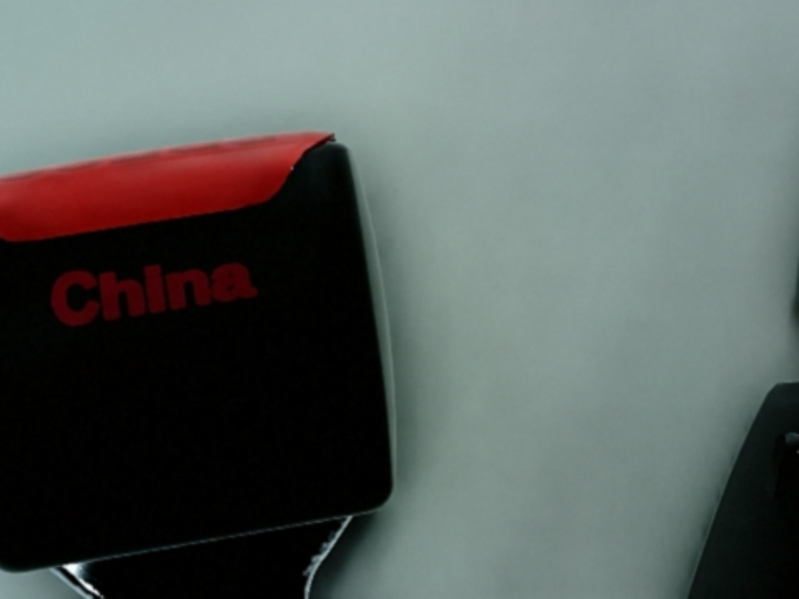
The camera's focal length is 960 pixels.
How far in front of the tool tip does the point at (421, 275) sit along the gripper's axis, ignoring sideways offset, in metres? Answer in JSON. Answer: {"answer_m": 0.056}
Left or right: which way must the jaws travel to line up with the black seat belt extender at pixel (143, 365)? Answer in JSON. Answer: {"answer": "left"}
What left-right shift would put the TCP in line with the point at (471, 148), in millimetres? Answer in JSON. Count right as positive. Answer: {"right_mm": 18}
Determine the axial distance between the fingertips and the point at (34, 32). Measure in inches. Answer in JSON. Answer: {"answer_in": 3.0}
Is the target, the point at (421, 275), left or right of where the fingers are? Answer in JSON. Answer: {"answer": "right"}
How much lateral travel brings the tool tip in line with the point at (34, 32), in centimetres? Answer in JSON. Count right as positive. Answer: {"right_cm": -4.6}
